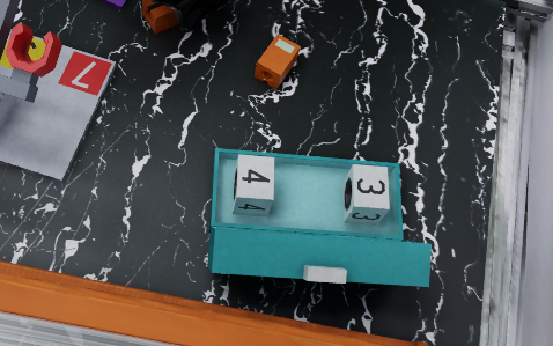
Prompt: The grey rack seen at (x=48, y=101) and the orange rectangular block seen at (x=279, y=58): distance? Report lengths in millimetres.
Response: 252

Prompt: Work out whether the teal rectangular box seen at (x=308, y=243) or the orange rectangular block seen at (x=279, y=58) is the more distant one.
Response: orange rectangular block

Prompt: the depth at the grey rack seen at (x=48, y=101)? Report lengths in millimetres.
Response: 797

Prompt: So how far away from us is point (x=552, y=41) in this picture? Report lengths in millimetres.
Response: 951

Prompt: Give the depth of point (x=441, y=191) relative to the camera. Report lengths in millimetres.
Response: 833

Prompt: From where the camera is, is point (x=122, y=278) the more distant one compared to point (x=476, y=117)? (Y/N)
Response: N.

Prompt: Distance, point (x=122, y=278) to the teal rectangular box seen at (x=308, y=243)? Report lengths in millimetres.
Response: 193

